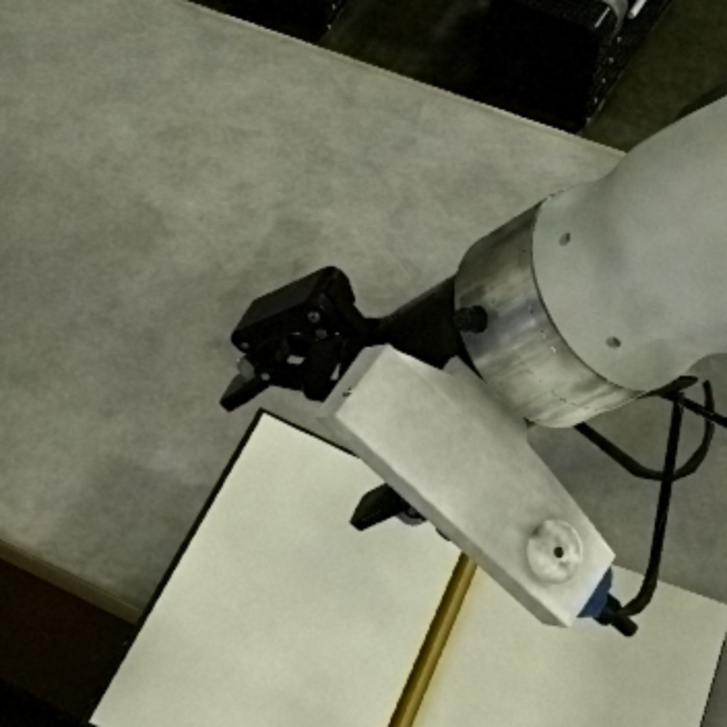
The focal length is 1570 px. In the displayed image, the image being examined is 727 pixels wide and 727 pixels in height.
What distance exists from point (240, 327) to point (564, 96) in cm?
127.6

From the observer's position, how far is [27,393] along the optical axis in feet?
3.487

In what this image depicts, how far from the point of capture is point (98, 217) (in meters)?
1.181

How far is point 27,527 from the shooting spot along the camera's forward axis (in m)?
0.990

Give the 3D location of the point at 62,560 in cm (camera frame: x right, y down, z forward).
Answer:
(-18.9, 12.4, 97.5)

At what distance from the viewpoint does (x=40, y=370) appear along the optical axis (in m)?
1.077

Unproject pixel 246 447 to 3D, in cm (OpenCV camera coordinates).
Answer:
(-7.1, 5.1, 95.7)

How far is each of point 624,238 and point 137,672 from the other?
1.337ft

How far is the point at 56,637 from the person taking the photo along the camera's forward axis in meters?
1.234

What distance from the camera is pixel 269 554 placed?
916 millimetres

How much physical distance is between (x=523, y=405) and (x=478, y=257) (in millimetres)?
63

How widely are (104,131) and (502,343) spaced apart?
0.694 m

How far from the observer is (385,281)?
1.158 m

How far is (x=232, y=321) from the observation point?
112.1 cm

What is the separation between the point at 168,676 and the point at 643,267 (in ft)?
1.321

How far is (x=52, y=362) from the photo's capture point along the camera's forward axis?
1.083 meters

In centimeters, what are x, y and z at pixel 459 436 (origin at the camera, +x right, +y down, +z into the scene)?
(3.7, 2.9, 61.9)
